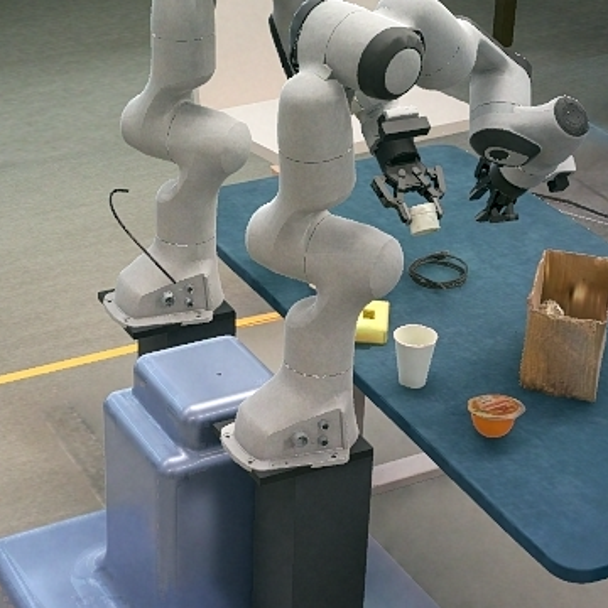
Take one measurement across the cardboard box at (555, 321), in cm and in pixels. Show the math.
Real size ~ 12.9 cm
Edges: (527, 315), (606, 332)
Apparent size = sqrt((606 - 527)**2 + (332 - 315)**2) = 81 px
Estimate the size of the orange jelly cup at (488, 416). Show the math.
Real size ~ 7.5 cm
Edges: (471, 416), (518, 416)
Apparent size = 518 - 471 = 47 px
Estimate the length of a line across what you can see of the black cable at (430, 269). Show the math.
Real size ~ 11.3 cm
Edges: (409, 269), (467, 269)
Apparent size = 467 - 409 = 58 px
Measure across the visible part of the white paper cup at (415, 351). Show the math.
Real size ~ 10.9 cm
Edges: (415, 324), (415, 388)
Apparent size = 388 - 324 = 64 px
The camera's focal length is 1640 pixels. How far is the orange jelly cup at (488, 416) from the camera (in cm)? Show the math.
Depth = focal length * real size / apparent size = 1640 * 7.5 / 47 = 261.7 cm
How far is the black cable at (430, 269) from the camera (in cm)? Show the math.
Depth = focal length * real size / apparent size = 1640 * 11.3 / 58 = 319.5 cm
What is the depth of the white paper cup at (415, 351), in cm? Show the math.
Depth = focal length * real size / apparent size = 1640 * 10.9 / 64 = 279.3 cm
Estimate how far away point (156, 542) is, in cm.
276.9
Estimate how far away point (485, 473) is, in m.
2.571
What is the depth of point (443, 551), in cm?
362.2
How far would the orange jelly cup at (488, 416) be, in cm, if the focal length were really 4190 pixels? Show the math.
Depth = focal length * real size / apparent size = 4190 * 7.5 / 47 = 668.6 cm
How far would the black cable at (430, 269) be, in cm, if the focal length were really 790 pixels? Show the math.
Depth = focal length * real size / apparent size = 790 * 11.3 / 58 = 153.9 cm
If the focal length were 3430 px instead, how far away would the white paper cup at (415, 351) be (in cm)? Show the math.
Depth = focal length * real size / apparent size = 3430 * 10.9 / 64 = 584.2 cm
